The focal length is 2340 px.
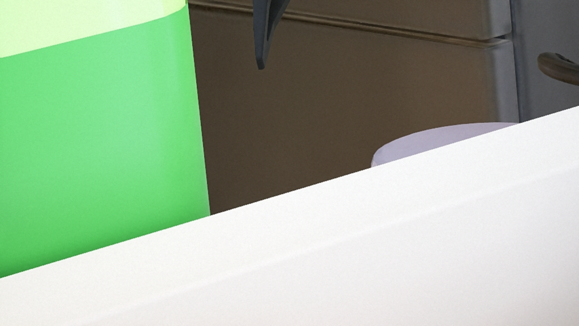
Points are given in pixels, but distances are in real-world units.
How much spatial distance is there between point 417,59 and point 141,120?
200.7 centimetres

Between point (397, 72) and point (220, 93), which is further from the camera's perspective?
point (220, 93)

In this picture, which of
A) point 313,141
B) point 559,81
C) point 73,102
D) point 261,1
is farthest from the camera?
point 313,141

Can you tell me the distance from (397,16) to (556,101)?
193 mm

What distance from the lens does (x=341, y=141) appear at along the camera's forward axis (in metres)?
2.65

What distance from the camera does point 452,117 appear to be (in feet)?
8.14

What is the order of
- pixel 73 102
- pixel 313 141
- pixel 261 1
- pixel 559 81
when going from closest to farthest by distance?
pixel 73 102 < pixel 261 1 < pixel 559 81 < pixel 313 141

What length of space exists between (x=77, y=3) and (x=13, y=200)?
0.144 ft

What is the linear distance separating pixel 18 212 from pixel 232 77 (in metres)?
2.31

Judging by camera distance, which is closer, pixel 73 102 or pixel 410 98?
pixel 73 102

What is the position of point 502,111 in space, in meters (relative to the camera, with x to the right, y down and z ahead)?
(0.222, -0.054, 2.442)

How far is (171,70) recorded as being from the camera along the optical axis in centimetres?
51.3

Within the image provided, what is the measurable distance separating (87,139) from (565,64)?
939 mm

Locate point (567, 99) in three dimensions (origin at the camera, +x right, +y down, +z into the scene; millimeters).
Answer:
(298, -68, 2510)

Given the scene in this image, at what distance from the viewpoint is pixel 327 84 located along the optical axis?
8.688 ft

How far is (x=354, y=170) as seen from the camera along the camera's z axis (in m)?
2.64

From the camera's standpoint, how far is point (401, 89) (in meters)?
2.54

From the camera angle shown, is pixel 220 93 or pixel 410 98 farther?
pixel 220 93

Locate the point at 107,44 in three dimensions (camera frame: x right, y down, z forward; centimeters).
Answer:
(-3.9, -2.5, 50.0)

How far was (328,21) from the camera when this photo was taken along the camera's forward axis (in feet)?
8.67

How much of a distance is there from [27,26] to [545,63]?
96.6 centimetres

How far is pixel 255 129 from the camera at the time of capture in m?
2.78

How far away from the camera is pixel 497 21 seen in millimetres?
2421
